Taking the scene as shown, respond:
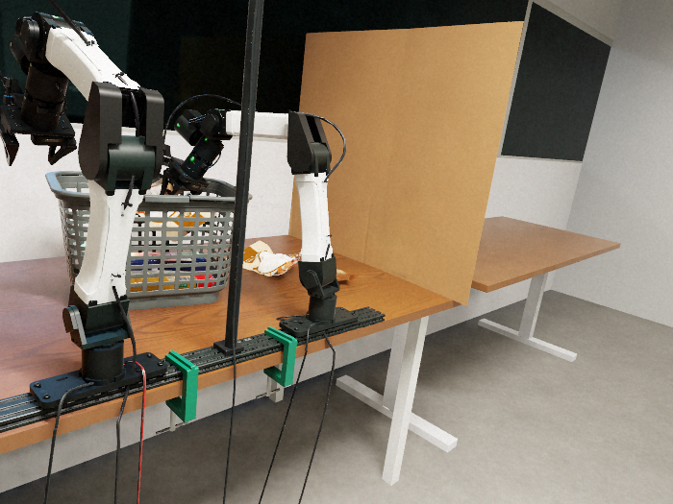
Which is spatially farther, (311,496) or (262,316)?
(311,496)

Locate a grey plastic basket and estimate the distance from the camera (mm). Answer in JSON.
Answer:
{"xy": [137, 301], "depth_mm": 1159}

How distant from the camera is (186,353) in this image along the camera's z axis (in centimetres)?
95.3

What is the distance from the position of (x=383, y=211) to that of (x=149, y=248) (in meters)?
0.838

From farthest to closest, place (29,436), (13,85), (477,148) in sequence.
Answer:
1. (477,148)
2. (13,85)
3. (29,436)

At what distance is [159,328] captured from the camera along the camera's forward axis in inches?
42.71

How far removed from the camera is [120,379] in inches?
31.57

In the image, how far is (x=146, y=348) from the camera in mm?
995

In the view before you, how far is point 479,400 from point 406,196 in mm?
1294

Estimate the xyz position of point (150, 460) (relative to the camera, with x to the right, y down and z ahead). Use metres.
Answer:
(-0.652, 0.731, 1.743)

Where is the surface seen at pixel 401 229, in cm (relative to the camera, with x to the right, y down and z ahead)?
(21.3, -7.2, 165.7)

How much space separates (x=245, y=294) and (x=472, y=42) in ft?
3.051

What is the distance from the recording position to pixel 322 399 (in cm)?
226.5

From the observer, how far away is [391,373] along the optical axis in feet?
7.106

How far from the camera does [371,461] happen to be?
1.895 m

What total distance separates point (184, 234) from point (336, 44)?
3.203ft

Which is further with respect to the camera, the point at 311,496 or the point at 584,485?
the point at 584,485

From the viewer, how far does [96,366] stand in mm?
773
